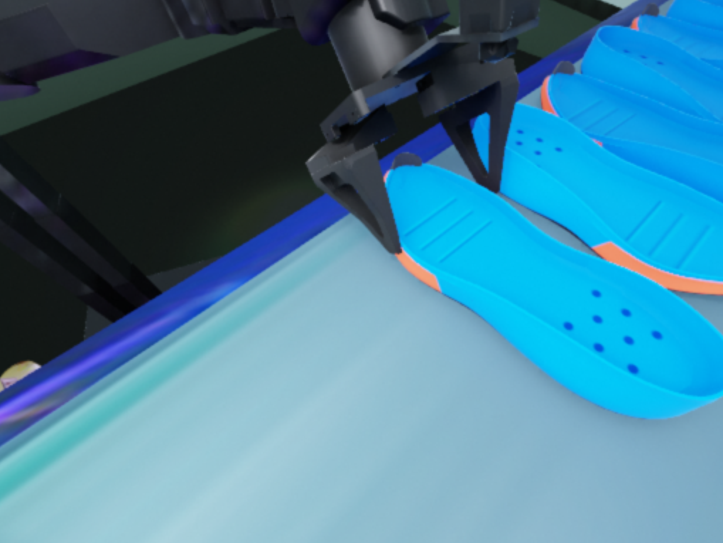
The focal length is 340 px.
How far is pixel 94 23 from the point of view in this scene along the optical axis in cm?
43.9

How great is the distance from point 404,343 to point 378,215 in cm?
8.5

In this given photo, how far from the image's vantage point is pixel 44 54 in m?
0.448

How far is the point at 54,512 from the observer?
17.2 centimetres

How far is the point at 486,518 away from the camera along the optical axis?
0.530ft

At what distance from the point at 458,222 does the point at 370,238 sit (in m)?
0.069

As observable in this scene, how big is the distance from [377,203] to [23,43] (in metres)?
0.535

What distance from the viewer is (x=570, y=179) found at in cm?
27.0

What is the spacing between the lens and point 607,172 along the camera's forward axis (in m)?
0.274

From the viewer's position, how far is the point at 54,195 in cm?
79.8

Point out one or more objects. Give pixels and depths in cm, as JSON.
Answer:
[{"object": "blue shoe sole", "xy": [604, 343], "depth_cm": 18.7}]

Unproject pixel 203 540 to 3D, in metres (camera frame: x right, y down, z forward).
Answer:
(-0.077, 0.133, 0.162)

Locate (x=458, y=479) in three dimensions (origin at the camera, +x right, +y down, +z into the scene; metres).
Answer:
(0.051, 0.110, 0.172)

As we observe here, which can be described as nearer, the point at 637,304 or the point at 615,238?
the point at 637,304

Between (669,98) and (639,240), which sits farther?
(669,98)

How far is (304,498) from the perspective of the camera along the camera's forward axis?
0.170 m

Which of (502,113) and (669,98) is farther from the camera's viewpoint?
(669,98)
